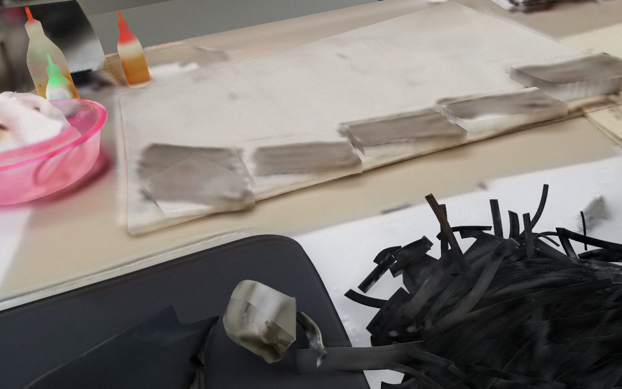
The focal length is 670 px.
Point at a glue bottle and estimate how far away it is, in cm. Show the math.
Position in the image: (138, 61)
Edge pixels: (118, 10), (140, 87)
Size in pixels = sqrt((140 - 118)^2 + (87 - 10)^2) = 80 px
True size ≈ 16.0 cm
Distance from the camera = focal length * true size / size in pixels = 670 * 16.0 / 80 = 134.0 cm
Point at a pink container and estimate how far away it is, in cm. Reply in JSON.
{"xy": [32, 172], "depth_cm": 100.1}
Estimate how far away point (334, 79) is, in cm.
127.6
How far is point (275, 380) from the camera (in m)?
0.603
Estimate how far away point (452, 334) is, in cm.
61.9
